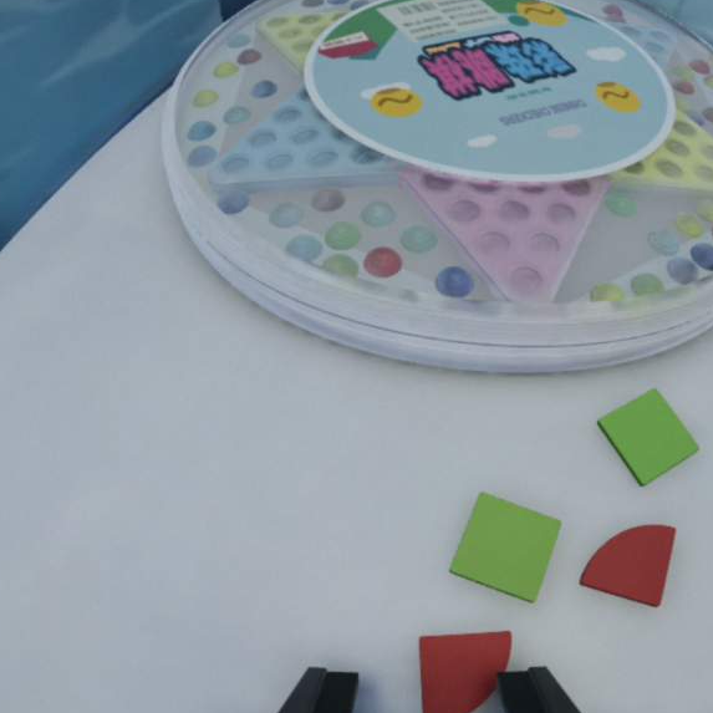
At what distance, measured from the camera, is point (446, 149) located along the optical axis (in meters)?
0.220

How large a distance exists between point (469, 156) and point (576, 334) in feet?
0.265

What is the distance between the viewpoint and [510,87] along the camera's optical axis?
0.242 metres

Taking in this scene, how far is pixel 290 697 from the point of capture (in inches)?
4.51

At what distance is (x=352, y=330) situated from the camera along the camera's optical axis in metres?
0.200

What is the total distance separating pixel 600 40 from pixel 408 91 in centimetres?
11.2

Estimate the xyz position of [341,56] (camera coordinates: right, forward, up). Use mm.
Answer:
(-9, 262, 137)

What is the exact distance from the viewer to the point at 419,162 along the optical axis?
0.217 m

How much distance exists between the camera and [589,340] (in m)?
0.184

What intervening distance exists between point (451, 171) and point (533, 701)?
173 mm

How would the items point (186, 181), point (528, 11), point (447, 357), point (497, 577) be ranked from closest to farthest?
point (497, 577) < point (447, 357) < point (186, 181) < point (528, 11)

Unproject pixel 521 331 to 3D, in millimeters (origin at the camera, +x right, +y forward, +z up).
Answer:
(50, 182, 8)

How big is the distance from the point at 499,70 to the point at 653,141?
7.5 centimetres

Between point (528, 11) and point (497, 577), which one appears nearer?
point (497, 577)

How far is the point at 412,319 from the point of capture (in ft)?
0.611

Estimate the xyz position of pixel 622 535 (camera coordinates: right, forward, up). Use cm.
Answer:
(7.9, 16.6, -5.3)

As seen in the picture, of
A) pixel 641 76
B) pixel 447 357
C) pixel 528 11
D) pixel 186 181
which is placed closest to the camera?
pixel 447 357

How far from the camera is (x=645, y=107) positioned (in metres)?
0.234

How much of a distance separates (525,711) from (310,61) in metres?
0.263

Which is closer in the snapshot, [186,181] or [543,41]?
[186,181]

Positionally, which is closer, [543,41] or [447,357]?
[447,357]

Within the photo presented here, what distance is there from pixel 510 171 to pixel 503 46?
0.310 ft

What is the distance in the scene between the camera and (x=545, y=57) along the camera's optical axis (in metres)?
0.256
